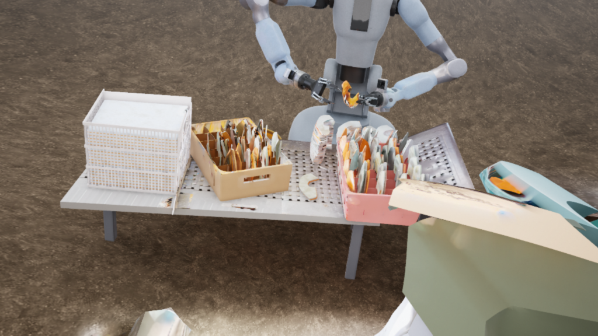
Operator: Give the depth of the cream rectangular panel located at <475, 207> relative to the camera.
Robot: Roughly 2.43 meters.
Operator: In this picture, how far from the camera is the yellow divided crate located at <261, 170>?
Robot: About 2.78 meters.
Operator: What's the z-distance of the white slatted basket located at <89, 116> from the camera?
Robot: About 2.70 meters from the camera.
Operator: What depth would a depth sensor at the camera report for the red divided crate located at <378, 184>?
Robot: Depth: 2.73 meters.
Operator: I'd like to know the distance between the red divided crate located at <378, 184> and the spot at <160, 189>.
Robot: Approximately 0.85 meters.
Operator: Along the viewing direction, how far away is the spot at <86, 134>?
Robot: The spot at <86, 134> sits about 2.66 meters away.
